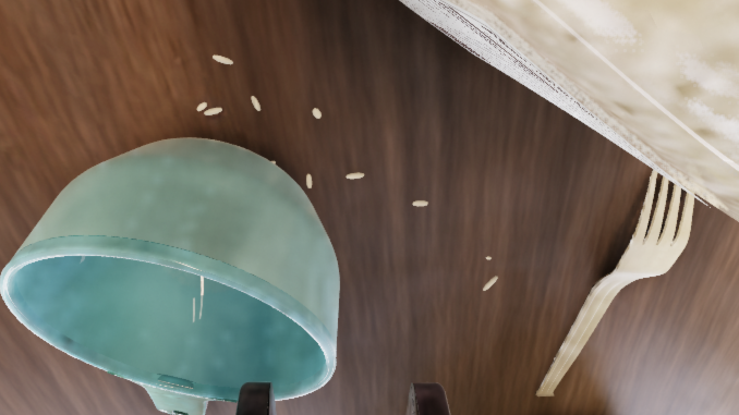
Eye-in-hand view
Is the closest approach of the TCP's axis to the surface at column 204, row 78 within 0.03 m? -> no
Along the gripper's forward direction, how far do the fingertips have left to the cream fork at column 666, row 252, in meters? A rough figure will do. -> 0.10 m
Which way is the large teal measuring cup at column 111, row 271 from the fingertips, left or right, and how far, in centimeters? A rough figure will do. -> left 8 cm
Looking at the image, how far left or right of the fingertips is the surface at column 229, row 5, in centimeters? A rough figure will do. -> left 3 cm
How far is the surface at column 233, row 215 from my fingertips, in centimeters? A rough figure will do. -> 5 cm
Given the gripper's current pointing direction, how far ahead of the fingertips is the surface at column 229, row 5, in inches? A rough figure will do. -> 4 in
